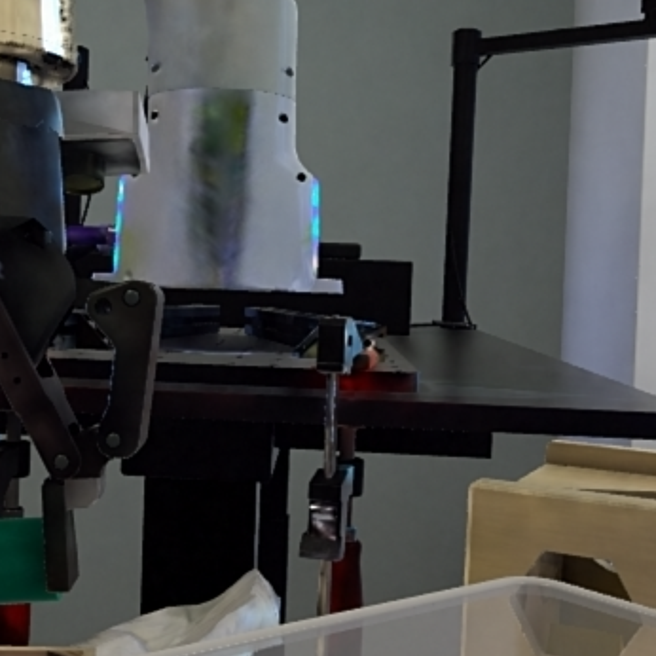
**Question:** Distance of the spot at (237, 450) from the lens? A rough figure will do. Say it as you would aloud.
**Answer:** twenty-seven inches

**Question:** Range to the spot at (158, 162)? A rough figure will do. Say it as you would aloud.
**Answer:** thirty inches

**Question:** Is it the spot at (167, 406) or the spot at (342, 302) that's closer to the camera?
**Answer:** the spot at (167, 406)

**Question:** So how far away from us is the spot at (323, 300) in this picture? A rough figure will do. Say it as you would aloud.
**Answer:** fifty-one inches

**Question:** So how far away from us is the spot at (127, 160) in this picture? A rough figure will do. Say it as you would aloud.
**Answer:** seventeen inches

